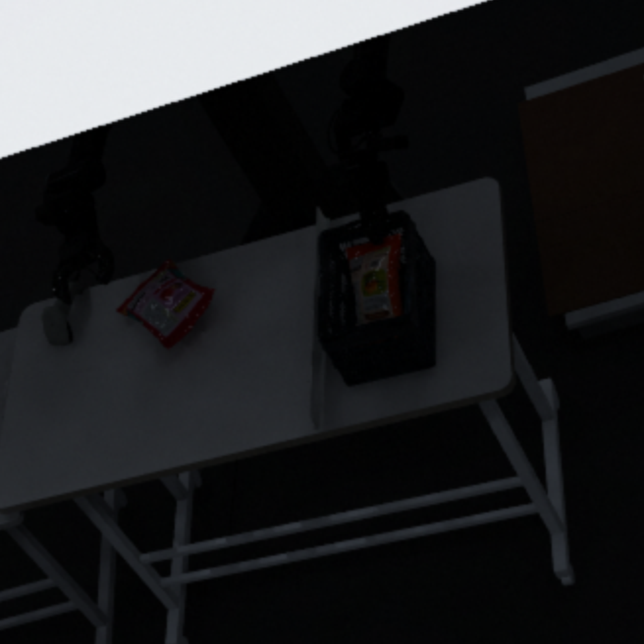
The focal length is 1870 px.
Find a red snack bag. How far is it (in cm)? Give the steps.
Pixel: (175, 293)
Opposite edges: (147, 328), (185, 276)
Size in the image = √((185 - 147)² + (328 - 276)²) = 64 px
Actual size ≈ 15.1 cm
Distance from the camera = focal length × actual size / size in the image = 1870 × 15.1 / 64 = 441.2 cm
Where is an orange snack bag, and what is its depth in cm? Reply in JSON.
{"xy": [370, 283], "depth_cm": 384.9}
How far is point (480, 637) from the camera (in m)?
4.29
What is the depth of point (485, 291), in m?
3.92
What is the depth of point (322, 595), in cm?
456.1
